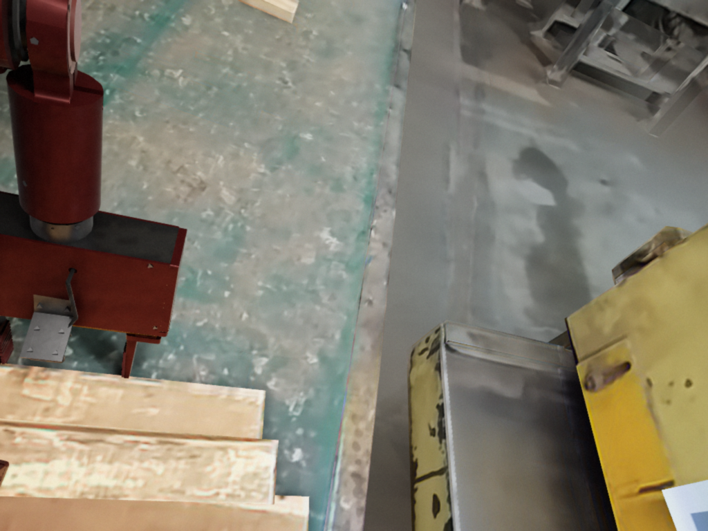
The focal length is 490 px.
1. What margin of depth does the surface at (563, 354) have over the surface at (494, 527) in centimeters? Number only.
16.8
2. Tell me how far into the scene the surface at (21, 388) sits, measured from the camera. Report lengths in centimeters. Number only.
41.6
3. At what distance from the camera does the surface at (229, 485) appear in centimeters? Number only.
43.3
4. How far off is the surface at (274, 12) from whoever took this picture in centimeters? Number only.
88.7
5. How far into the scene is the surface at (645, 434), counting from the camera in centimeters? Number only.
52.7
